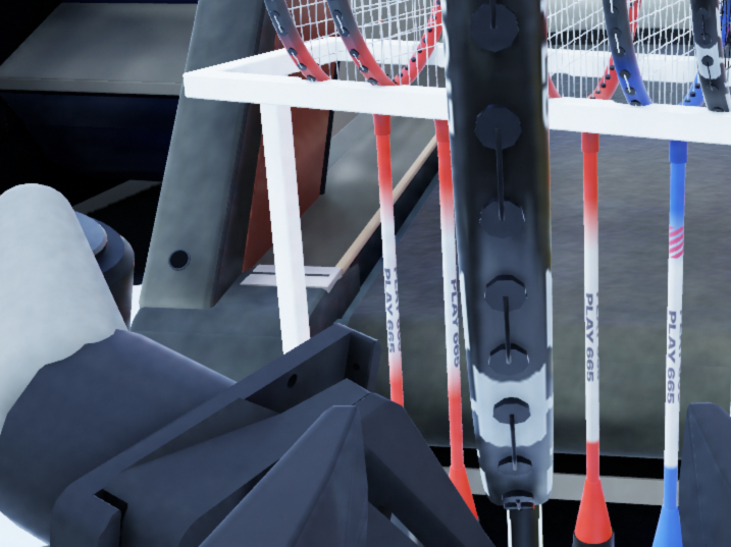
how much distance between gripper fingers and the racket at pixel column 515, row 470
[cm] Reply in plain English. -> The racket at pixel column 515, row 470 sits 3.2 centimetres from the gripper's fingertips.
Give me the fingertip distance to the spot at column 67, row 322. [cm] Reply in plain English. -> The gap between the jaw tips and the spot at column 67, row 322 is about 19.8 centimetres.
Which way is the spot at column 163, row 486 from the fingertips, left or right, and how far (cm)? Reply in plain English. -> The arm's lateral step to align the jaws with the spot at column 163, row 486 is 7.3 centimetres left.
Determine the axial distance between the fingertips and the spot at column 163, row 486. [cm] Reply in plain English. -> The axial distance from the jaws to the spot at column 163, row 486 is 7.7 centimetres.
